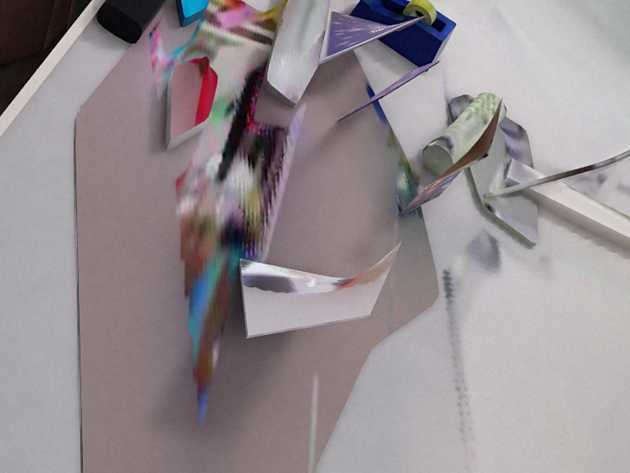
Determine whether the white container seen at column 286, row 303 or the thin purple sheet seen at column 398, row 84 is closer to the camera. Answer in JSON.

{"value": "white container"}

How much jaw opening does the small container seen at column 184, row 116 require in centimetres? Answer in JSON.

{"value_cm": 6}

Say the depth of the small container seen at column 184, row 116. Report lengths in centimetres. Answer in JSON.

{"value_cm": 168}

